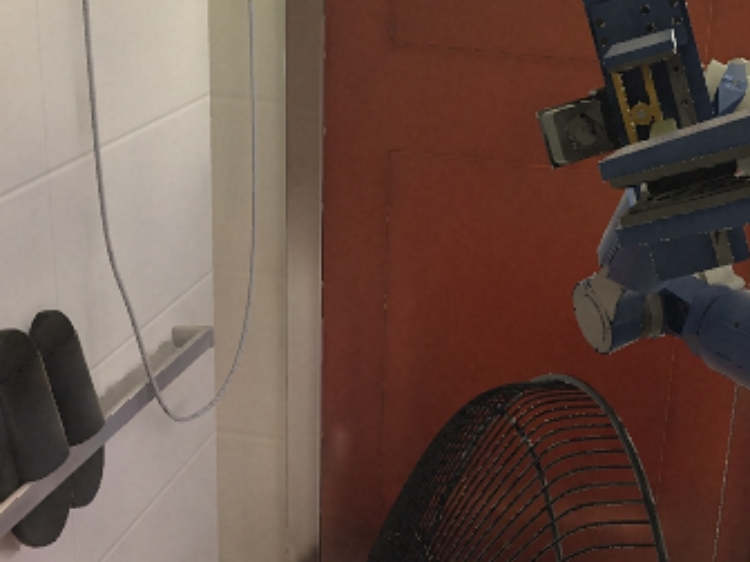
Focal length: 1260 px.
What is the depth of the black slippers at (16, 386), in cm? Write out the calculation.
Physical size ≈ 18.7 cm
Endpoints: (5, 327), (35, 481)
Size in the image = √((35 − 5)² + (481 − 327)²) = 157 px
Distance = focal length × physical size / size in the image = 1260 × 18.7 / 157 = 150.1 cm
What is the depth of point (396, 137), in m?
1.986
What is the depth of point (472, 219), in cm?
201.1
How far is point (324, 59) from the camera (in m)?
1.960
